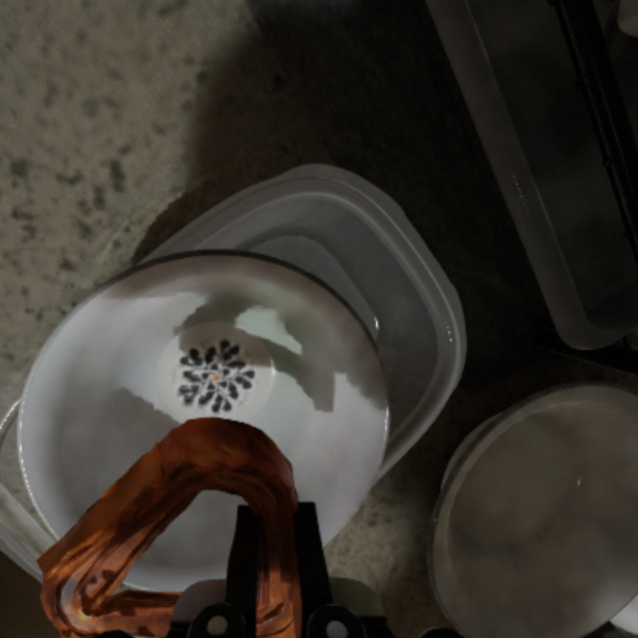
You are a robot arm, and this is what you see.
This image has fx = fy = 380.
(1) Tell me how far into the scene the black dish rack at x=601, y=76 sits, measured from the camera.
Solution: 0.153 metres
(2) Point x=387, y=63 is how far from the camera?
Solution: 0.204 metres
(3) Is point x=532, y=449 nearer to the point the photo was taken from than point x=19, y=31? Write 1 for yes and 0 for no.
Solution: 0
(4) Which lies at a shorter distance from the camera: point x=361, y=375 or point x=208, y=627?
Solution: point x=208, y=627
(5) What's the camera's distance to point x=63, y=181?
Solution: 0.171 metres
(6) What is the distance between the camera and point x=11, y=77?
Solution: 0.155 metres
